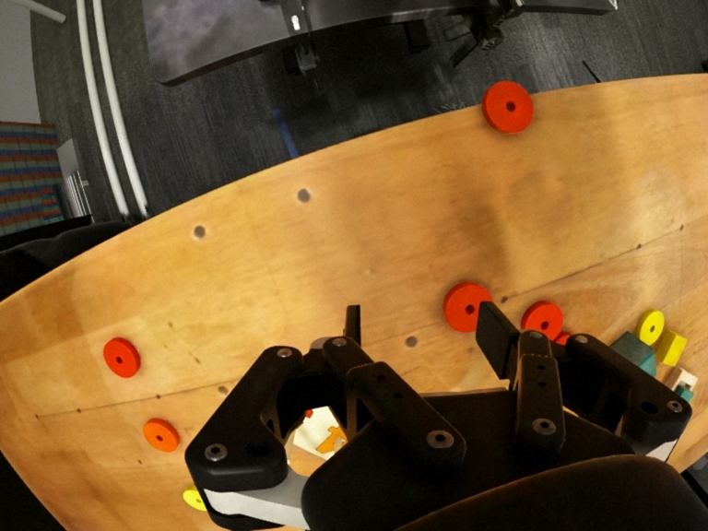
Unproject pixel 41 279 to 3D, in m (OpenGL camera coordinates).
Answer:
(-0.295, -0.014, -0.245)

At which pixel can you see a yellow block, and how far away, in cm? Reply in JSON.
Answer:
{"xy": [668, 357], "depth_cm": 25.5}

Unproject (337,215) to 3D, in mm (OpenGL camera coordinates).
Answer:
(-11, 34, -236)

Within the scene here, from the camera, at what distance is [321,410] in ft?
0.859

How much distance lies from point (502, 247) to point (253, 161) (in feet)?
3.143

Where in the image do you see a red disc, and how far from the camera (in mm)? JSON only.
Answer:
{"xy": [505, 124], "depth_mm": 211}

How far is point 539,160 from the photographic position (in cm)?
22.6

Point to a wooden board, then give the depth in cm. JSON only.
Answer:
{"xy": [678, 376], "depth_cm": 26.9}

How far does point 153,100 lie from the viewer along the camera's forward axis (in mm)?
982

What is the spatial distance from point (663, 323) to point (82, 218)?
126.7cm

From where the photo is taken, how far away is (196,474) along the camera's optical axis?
0.064 metres

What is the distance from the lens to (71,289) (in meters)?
0.248

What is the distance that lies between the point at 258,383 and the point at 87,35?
5.067ft

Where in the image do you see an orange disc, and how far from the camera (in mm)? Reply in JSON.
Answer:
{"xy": [168, 433], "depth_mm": 273}

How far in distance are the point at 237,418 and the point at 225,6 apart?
1.345ft

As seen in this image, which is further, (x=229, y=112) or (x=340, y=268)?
(x=229, y=112)

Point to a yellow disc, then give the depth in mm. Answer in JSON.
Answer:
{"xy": [647, 323], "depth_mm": 251}

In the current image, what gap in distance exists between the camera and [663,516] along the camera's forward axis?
0.075 feet

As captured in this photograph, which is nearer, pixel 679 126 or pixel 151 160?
pixel 679 126

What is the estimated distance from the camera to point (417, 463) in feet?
0.215

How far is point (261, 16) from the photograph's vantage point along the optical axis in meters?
0.308

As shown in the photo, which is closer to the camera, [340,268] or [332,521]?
[332,521]
